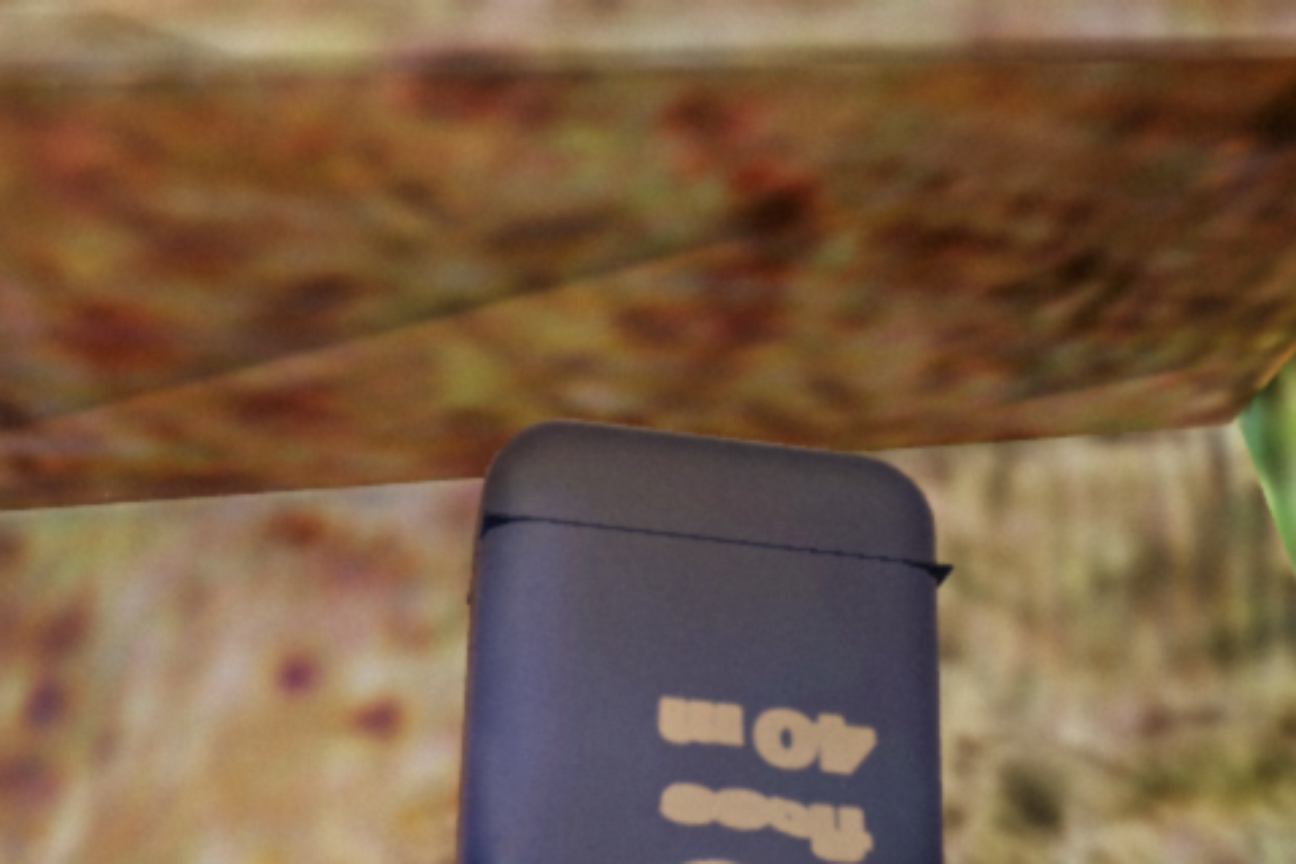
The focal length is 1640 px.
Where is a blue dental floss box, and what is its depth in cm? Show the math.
Location: (749, 684)
Edges: (462, 746), (941, 759)
Apparent span = sqrt((941 - 462)^2 + (759 - 746)^2) = 479 px
Actual span ≈ 3.7 cm
Depth = focal length * actual span / apparent span = 1640 * 3.7 / 479 = 12.7 cm
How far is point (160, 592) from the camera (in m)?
0.205
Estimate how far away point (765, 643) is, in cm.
12.8
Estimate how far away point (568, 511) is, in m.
0.131
